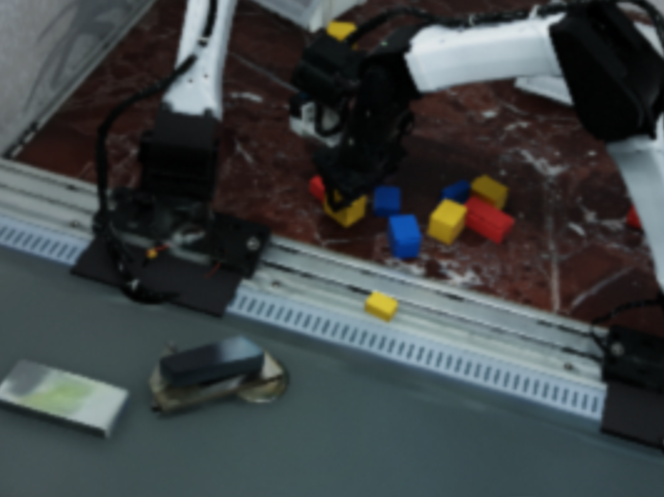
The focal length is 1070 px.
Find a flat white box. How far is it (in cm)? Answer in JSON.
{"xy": [23, 395], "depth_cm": 105.7}
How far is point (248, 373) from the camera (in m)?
1.112
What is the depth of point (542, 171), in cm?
145.8
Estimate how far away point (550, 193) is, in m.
1.425
